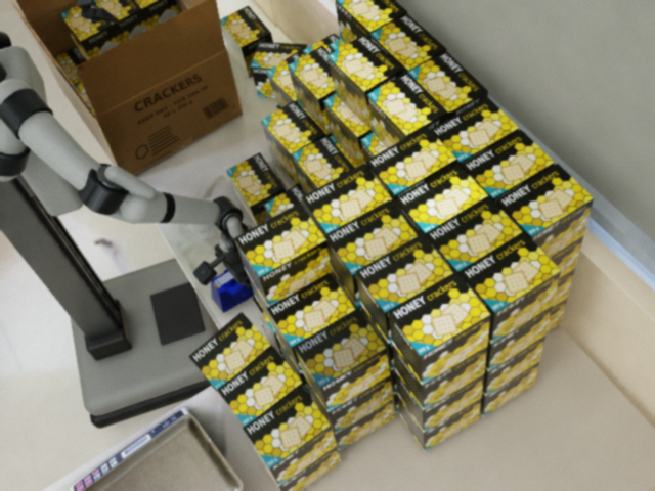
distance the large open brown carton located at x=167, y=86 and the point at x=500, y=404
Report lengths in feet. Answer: About 3.8ft.
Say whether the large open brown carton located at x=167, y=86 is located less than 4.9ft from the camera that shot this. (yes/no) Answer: No.
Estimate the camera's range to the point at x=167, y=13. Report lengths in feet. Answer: About 7.8ft.
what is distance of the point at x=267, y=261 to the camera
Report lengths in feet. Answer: About 5.0ft.
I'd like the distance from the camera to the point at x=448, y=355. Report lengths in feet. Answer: About 4.7ft.
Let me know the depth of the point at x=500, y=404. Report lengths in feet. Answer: About 6.0ft.
